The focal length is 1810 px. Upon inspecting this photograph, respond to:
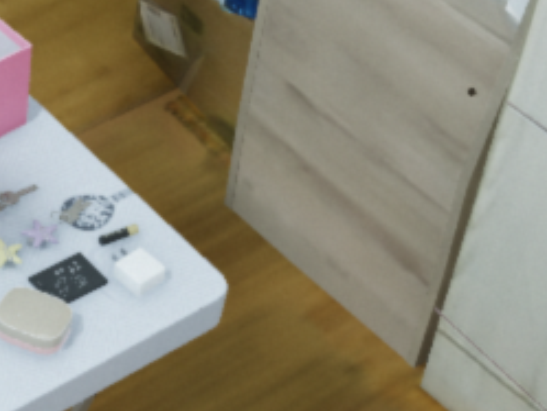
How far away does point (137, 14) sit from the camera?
10.203ft

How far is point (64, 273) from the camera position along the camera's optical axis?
1781mm

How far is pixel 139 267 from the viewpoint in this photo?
1.783m

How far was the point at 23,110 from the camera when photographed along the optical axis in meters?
1.918

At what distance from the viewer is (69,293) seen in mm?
1763

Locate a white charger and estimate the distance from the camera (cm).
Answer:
[132,271], 177.7 cm

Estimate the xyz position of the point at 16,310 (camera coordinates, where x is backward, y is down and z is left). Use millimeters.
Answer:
(-1705, 100, 244)

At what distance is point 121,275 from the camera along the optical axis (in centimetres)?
178.3

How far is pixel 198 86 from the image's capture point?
3020 millimetres

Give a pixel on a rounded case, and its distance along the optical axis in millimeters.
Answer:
(34,319), 1701 millimeters

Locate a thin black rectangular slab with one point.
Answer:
(82, 273)

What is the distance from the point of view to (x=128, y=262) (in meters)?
1.784
